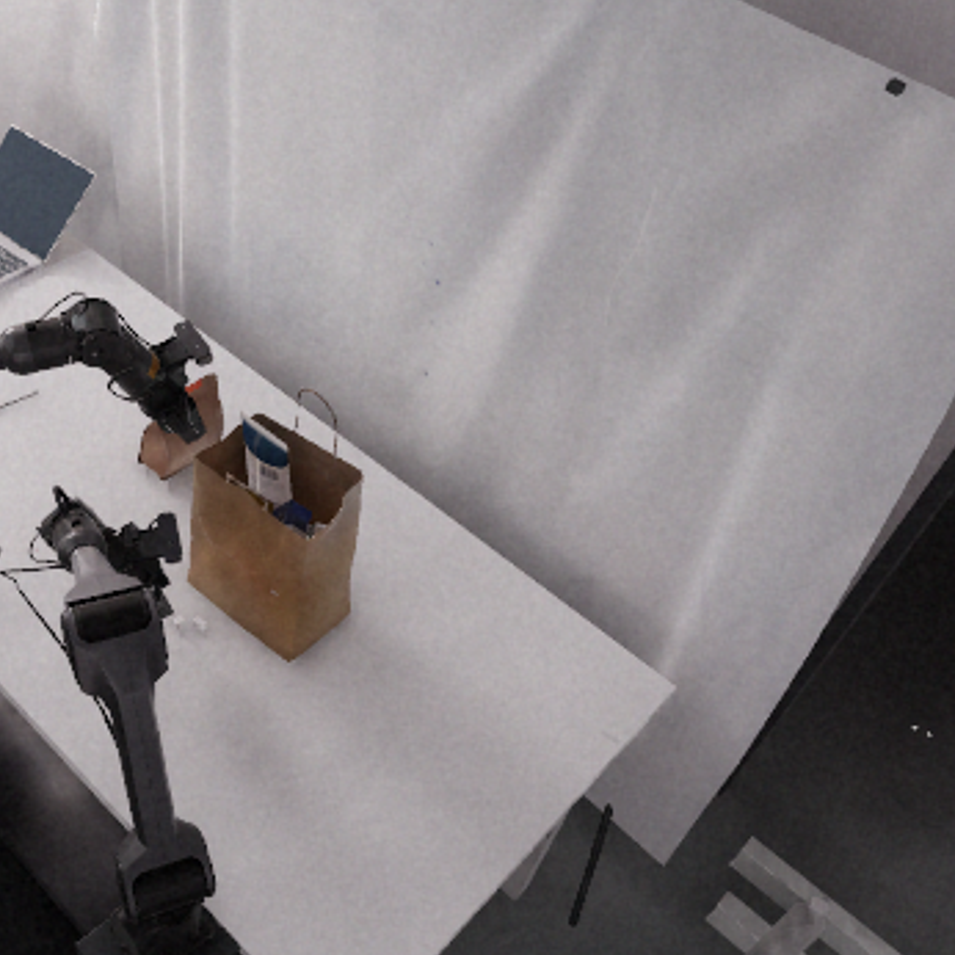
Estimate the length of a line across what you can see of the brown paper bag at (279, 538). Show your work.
Actual size ≈ 23.4 cm
Edge pixels: (190, 530), (355, 545)
Size in the image = √((355 − 190)² + (545 − 530)²) = 166 px
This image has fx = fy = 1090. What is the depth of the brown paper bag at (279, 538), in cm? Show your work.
Distance = focal length × actual size ÷ size in the image = 1090 × 23.4 ÷ 166 = 153.7 cm
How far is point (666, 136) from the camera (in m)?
1.27
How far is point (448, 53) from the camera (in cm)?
146.9
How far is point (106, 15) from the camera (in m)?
2.03
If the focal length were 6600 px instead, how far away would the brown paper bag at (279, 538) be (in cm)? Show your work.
Distance = focal length × actual size ÷ size in the image = 6600 × 23.4 ÷ 166 = 930.4 cm
